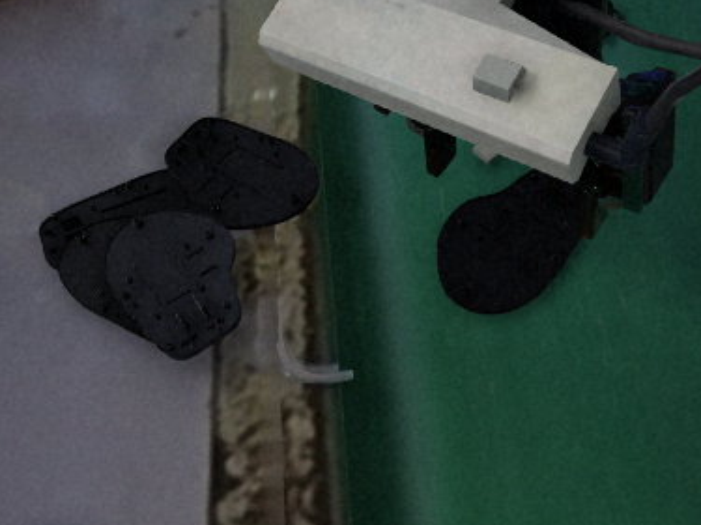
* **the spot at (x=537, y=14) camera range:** 14.4 in
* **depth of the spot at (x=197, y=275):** 20.8 in
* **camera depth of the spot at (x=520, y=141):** 12.3 in
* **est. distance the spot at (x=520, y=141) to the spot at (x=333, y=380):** 8.0 in
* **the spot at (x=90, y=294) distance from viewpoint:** 21.5 in
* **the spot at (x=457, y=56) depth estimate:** 13.0 in
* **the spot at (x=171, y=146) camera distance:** 23.8 in
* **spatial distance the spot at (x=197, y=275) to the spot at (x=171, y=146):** 4.6 in
